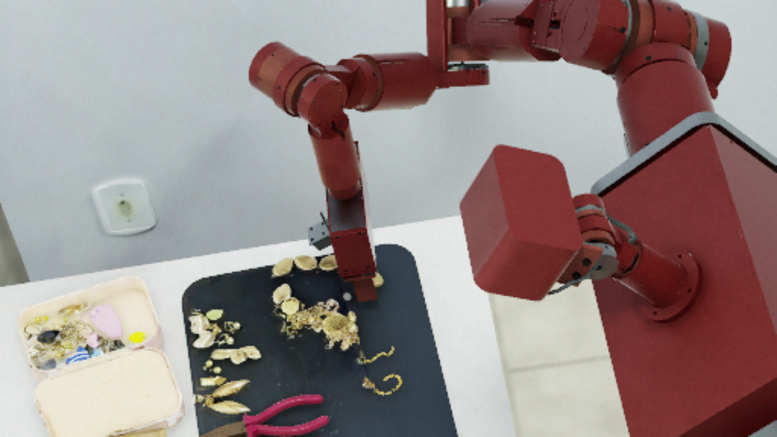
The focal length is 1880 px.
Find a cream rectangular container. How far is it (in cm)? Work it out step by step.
Location: (140, 393)
Opposite edges: (37, 386), (160, 348)
Apparent size = sqrt((160 - 37)^2 + (386 - 348)^2) = 129 px
Physical size: about 15.2 cm
Depth = focal length * physical size / apparent size = 1880 * 15.2 / 129 = 221.5 cm
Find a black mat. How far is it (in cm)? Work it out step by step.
Location: (381, 314)
Opposite edges: (190, 370), (433, 338)
Apparent size = sqrt((433 - 190)^2 + (370 - 338)^2) = 245 px
Physical size: about 29.3 cm
Depth = focal length * physical size / apparent size = 1880 * 29.3 / 245 = 224.8 cm
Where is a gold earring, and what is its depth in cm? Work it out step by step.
Location: (243, 352)
Opposite edges: (211, 358), (259, 353)
Apparent size = sqrt((259 - 211)^2 + (358 - 353)^2) = 48 px
Physical size: about 5.7 cm
Depth = focal length * physical size / apparent size = 1880 * 5.7 / 48 = 223.2 cm
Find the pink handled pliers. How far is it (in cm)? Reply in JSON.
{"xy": [246, 427], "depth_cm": 215.6}
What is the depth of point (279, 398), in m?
2.196
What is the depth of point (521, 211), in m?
1.537
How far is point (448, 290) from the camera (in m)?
2.321
